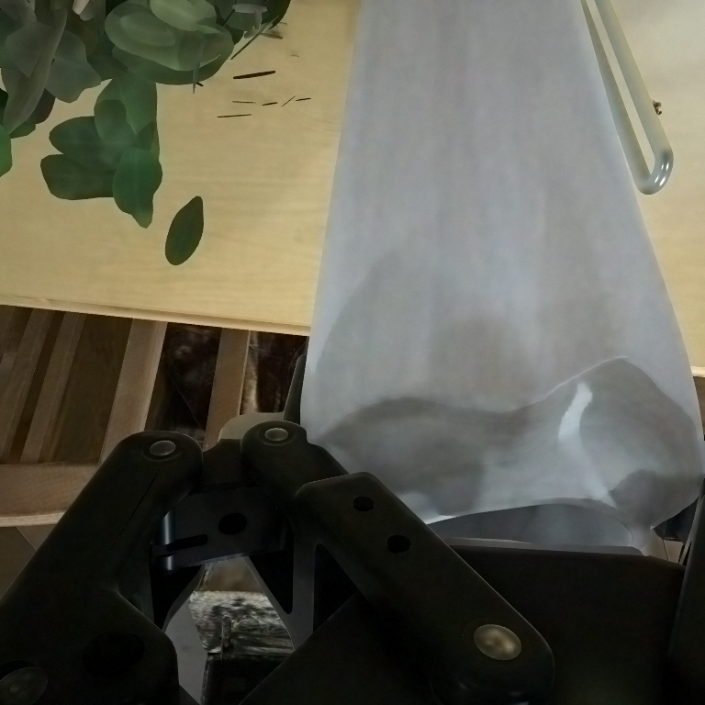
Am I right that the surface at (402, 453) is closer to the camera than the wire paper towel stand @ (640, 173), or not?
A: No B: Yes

B

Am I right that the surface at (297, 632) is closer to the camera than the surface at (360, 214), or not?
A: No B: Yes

B

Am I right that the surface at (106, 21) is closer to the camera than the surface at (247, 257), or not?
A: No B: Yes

B

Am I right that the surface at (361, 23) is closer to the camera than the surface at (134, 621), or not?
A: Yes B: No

B

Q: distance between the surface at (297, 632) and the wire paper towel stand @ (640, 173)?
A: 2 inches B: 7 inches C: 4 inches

B

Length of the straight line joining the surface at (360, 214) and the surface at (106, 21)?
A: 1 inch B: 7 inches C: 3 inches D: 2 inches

B

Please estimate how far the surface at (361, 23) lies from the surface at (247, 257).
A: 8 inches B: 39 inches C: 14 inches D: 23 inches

C

